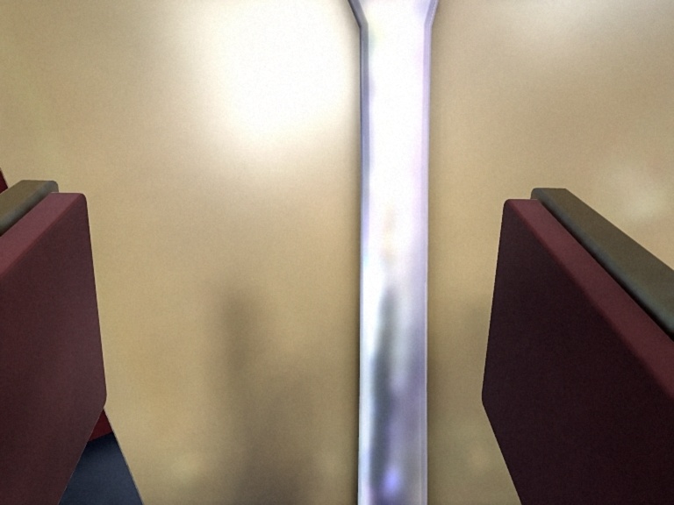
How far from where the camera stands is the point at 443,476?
0.497ft

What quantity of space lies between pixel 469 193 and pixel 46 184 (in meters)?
0.10

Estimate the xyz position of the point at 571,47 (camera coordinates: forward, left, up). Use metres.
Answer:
(0.146, -0.047, 0.041)

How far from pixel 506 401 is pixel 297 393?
0.09 m

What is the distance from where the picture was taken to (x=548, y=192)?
70 millimetres

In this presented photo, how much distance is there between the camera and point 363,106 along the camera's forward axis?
14.3cm

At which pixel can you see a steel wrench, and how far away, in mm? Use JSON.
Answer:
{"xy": [402, 396], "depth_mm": 146}

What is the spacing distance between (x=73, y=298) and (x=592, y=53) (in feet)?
0.39

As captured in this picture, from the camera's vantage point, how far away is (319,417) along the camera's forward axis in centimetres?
15.1

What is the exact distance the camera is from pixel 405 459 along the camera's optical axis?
14.7cm

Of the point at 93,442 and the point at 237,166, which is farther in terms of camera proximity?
the point at 93,442

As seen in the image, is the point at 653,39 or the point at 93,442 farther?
the point at 93,442

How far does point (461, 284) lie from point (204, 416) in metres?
0.06

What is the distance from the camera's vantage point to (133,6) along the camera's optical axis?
5.74 inches

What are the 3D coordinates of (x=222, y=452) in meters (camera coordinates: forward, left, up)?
(0.152, 0.024, -0.042)

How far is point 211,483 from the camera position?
0.498ft

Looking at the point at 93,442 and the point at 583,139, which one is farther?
the point at 93,442

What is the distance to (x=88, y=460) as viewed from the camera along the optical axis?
1000 mm
